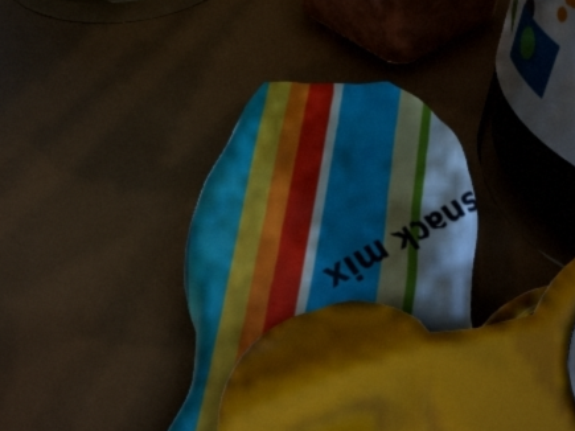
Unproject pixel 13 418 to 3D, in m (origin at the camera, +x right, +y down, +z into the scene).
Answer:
(-0.045, 0.034, 0.108)

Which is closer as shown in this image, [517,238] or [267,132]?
[267,132]

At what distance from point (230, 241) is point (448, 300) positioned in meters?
0.03

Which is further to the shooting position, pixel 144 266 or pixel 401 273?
pixel 144 266

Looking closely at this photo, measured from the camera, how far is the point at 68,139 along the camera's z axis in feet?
0.51

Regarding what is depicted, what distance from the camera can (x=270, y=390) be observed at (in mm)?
82

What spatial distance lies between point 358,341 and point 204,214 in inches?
1.17

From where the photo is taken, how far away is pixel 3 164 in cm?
15.0

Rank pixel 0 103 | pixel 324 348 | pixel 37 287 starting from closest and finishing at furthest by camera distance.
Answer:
pixel 324 348, pixel 37 287, pixel 0 103

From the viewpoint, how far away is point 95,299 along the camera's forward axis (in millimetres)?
124

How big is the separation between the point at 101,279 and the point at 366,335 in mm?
64

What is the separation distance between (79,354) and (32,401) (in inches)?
0.43

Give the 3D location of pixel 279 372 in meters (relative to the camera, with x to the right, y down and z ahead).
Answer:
(-0.001, 0.020, 0.083)

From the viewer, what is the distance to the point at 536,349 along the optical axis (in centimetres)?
7.7

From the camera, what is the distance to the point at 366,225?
94mm

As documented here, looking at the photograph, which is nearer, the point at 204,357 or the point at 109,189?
the point at 204,357

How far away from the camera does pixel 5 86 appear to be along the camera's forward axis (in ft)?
0.56

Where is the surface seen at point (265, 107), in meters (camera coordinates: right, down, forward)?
(-0.003, -0.016, 0.100)

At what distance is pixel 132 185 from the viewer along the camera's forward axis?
145 millimetres

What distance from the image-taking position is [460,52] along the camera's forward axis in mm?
181

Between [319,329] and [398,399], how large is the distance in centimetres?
1.4

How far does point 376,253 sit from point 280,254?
13 millimetres

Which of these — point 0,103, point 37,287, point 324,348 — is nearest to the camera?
point 324,348
